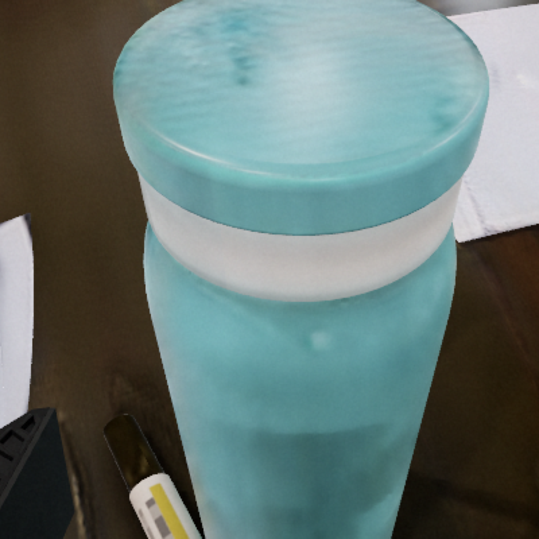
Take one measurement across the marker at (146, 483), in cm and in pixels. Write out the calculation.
True size ≈ 1.5 cm
Edge pixels: (129, 493), (165, 474)
Size in the image = √((165 - 129)² + (493 - 474)²) = 41 px
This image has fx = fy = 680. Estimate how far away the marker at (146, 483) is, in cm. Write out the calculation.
Distance = focal length · true size / size in the image = 680 · 1.5 / 41 = 24.9 cm
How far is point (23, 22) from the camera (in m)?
0.52
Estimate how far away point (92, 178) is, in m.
0.40
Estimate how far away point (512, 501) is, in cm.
26.9
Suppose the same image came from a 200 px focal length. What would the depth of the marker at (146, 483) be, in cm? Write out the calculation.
Distance = focal length · true size / size in the image = 200 · 1.5 / 41 = 7.3 cm
